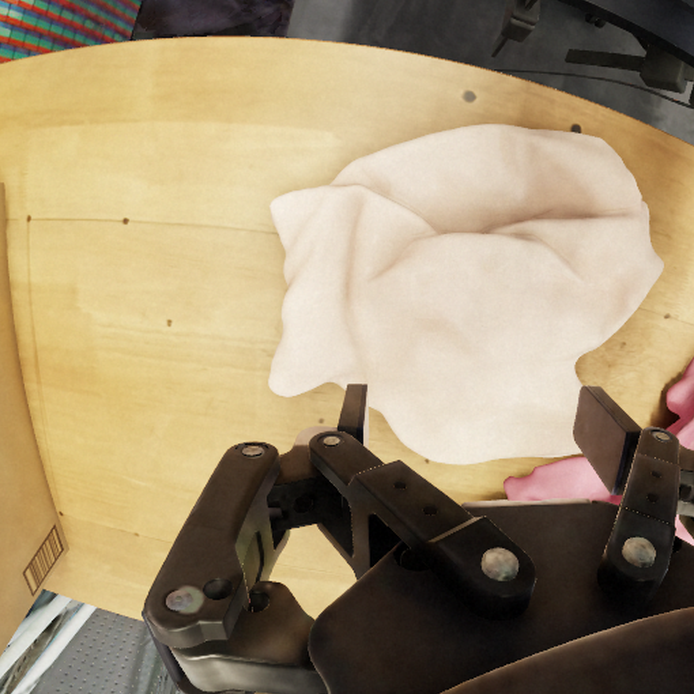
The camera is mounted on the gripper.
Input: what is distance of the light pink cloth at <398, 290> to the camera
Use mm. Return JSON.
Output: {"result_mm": 265}
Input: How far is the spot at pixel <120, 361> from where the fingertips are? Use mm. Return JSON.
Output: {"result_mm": 309}
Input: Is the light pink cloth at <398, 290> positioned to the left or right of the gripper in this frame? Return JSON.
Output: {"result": "left"}
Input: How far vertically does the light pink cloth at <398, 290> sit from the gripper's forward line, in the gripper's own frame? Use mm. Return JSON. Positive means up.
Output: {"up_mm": 16}
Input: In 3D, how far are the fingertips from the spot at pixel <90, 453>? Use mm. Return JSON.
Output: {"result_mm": 380}
